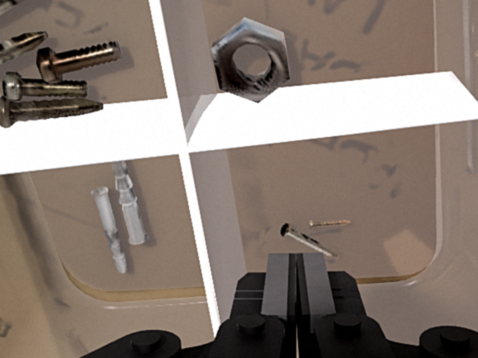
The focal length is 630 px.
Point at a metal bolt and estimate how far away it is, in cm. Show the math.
Position in the image: (13, 84)
Edge pixels: (2, 86), (88, 86)
Size in the image = 88 - 2 = 86 px
Real size ≈ 3.0 cm
Depth = focal length · real size / size in the image = 630 · 3.0 / 86 = 22.0 cm
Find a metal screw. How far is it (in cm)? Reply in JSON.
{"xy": [7, 108], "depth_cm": 22.9}
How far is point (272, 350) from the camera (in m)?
0.106
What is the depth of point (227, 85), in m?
0.223
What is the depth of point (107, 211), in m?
0.255
